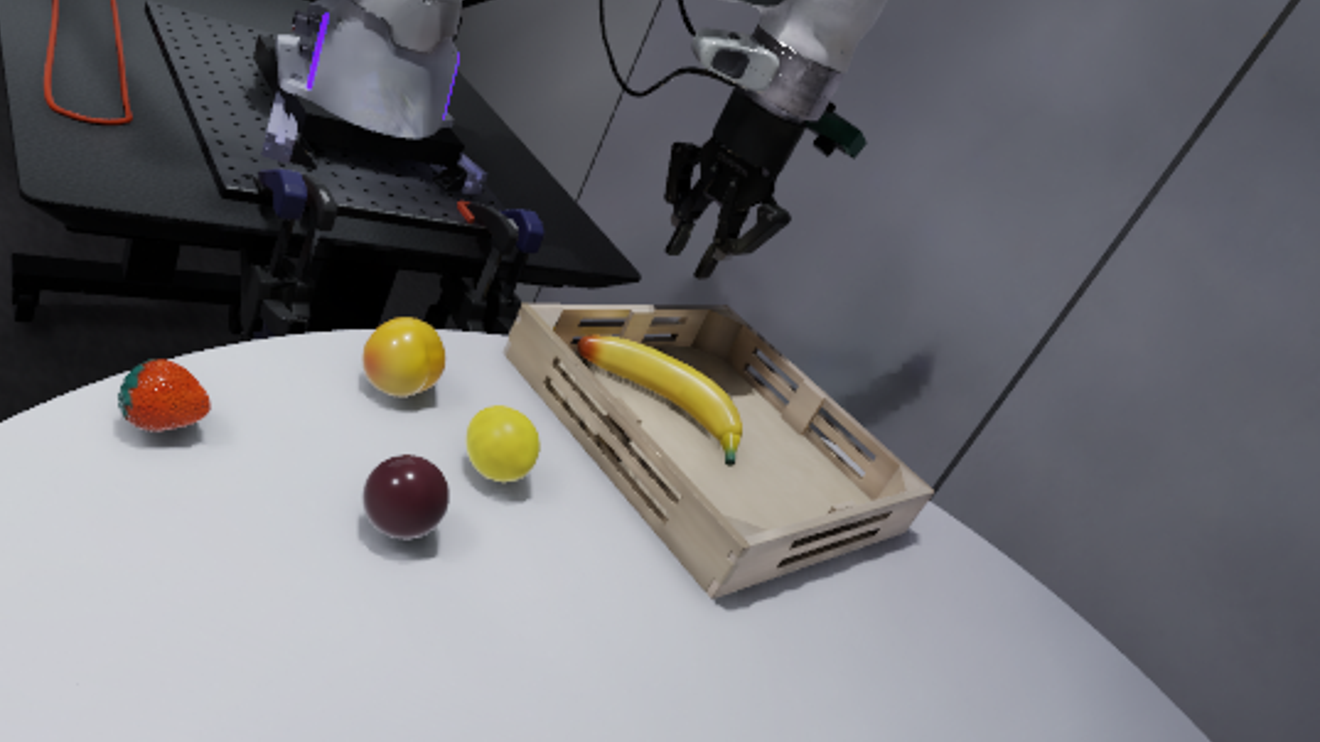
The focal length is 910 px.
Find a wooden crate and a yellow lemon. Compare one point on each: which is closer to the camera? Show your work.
Wooden crate: pixel (800, 514), depth ≈ 79.4 cm
Yellow lemon: pixel (492, 431), depth ≈ 63.7 cm
Compare the depths: 63.7 < 79.4
Closer: yellow lemon
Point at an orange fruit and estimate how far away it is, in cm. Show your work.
Pixel: (409, 340)
Edges: (361, 356), (444, 356)
Apparent span = 444 - 361 = 83 px
Physical span ≈ 6.0 cm
Depth = focal length * physical span / apparent span = 910 * 6.0 / 83 = 65.8 cm
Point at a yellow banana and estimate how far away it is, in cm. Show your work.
Pixel: (709, 404)
Edges: (604, 336), (739, 437)
Apparent span = sqrt((739 - 604)^2 + (437 - 336)^2) = 169 px
Physical span ≈ 15.5 cm
Depth = focal length * physical span / apparent span = 910 * 15.5 / 169 = 83.5 cm
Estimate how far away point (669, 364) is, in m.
0.849
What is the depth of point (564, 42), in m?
2.411
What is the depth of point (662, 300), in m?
2.072
